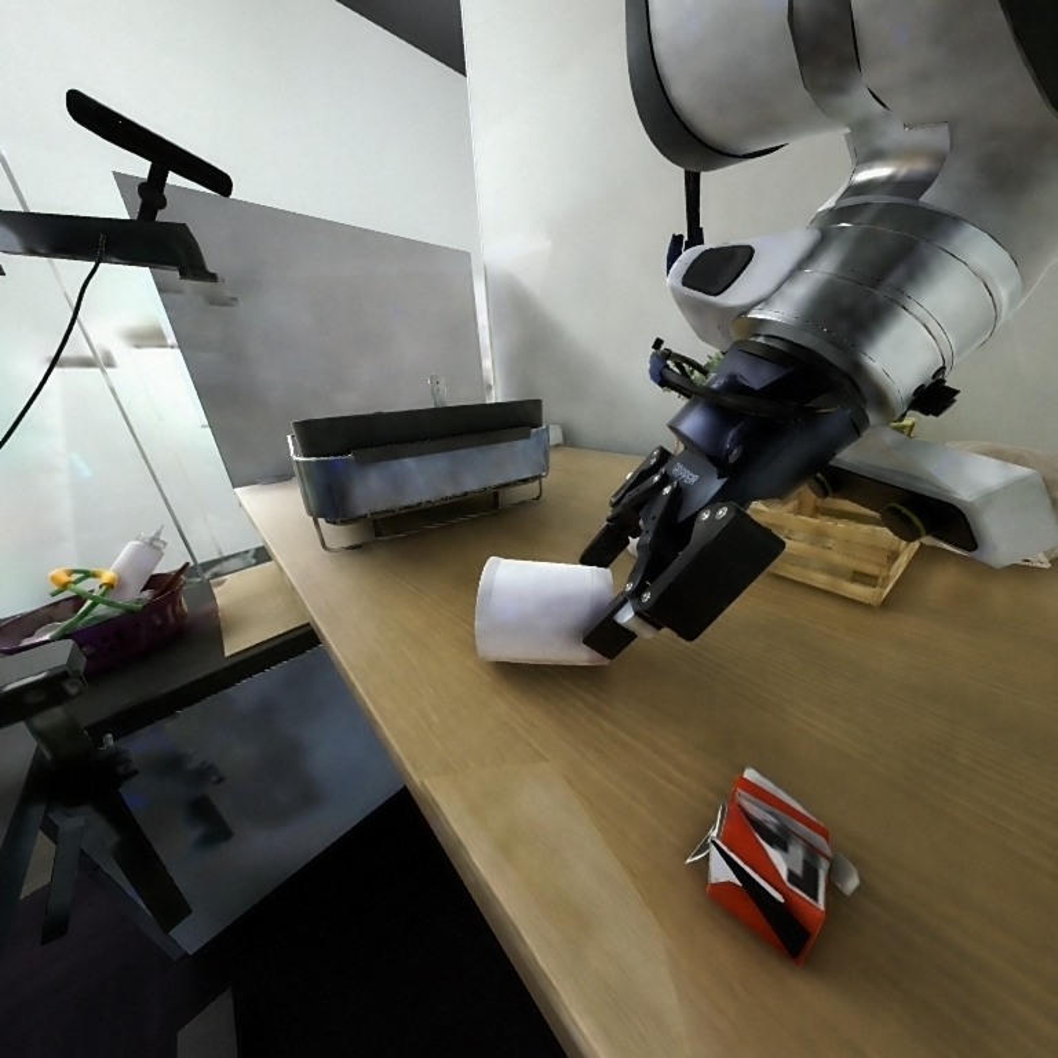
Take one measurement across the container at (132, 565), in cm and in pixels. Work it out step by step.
Physical size: about 17.9 cm
Edge pixels: (78, 569), (120, 668)
Size in pixels = sqrt((120 - 78)^2 + (668 - 569)^2) = 108 px
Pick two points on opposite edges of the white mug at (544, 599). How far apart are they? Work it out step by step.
Physical size: about 6.4 cm
Edge pixels: (541, 663), (546, 562)
Size in pixels = sqrt((546 - 541)^2 + (663 - 562)^2) = 101 px
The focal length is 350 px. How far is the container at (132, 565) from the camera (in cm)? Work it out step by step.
Depth = focal length * physical size / size in pixels = 350 * 17.9 / 108 = 58.0 cm
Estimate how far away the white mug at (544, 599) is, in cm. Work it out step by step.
Depth = focal length * physical size / size in pixels = 350 * 6.4 / 101 = 22.2 cm
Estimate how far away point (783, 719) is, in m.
0.198
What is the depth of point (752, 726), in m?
0.196
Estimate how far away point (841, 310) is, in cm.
13.5
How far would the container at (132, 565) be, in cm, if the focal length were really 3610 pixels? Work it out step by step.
Depth = focal length * physical size / size in pixels = 3610 * 17.9 / 108 = 598.3 cm
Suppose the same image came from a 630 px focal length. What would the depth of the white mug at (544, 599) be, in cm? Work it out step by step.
Depth = focal length * physical size / size in pixels = 630 * 6.4 / 101 = 39.9 cm
